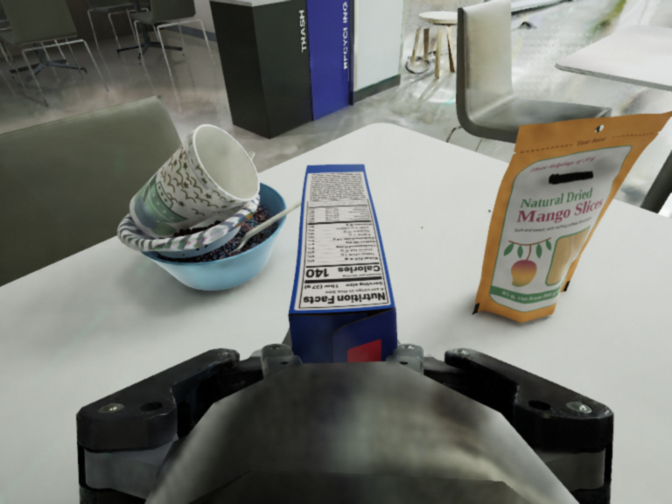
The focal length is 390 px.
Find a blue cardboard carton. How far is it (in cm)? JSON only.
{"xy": [353, 290], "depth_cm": 14.7}
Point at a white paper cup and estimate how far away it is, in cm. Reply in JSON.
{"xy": [234, 170], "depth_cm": 44.9}
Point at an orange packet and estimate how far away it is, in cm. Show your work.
Pixel: (540, 203)
Opposite edges: (481, 310), (597, 118)
Size in pixels = √((597 - 481)² + (310 - 118)²) = 224 px
True size ≈ 20.9 cm
Depth = focal length × true size / size in pixels = 390 × 20.9 / 224 = 36.4 cm
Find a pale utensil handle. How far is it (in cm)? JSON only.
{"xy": [252, 234], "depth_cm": 45.0}
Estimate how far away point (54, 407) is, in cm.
34.9
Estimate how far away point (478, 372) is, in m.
0.132
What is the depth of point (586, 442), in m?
0.096
